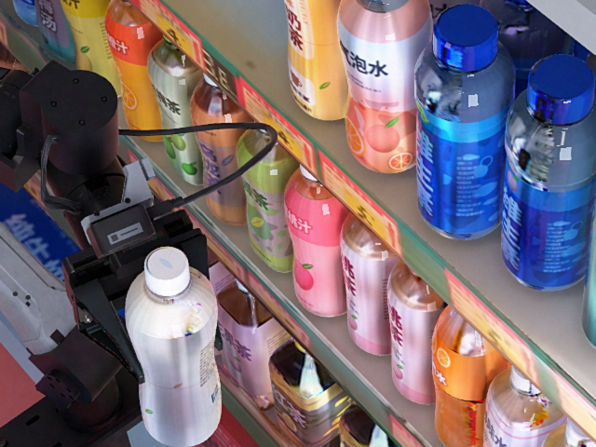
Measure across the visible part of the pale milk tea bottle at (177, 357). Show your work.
True span ≈ 5.5 cm
Edges: (139, 361), (214, 354)
Span in the image = √((214 - 139)² + (361 - 354)²) = 75 px
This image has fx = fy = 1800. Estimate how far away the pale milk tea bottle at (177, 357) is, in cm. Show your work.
Distance = focal length × true span / span in the image = 1800 × 5.5 / 75 = 132.0 cm
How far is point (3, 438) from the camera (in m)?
1.77
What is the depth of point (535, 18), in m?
1.22
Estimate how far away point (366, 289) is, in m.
1.56
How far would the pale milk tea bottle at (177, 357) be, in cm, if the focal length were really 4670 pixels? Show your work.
Distance = focal length × true span / span in the image = 4670 × 5.5 / 75 = 342.5 cm
